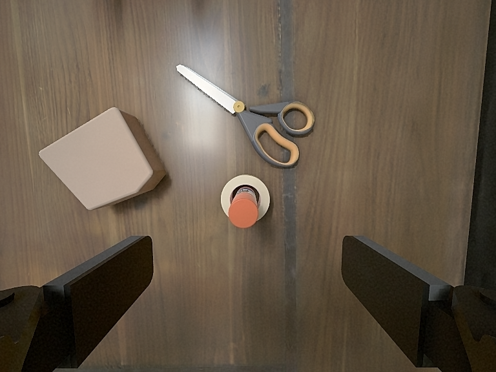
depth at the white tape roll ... 23.2 centimetres
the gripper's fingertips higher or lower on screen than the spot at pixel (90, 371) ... higher
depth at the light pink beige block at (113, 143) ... 21.7 centimetres
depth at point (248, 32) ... 24.1 centimetres
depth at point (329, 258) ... 26.9 centimetres
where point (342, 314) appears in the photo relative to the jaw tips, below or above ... below
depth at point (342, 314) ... 27.7 centimetres
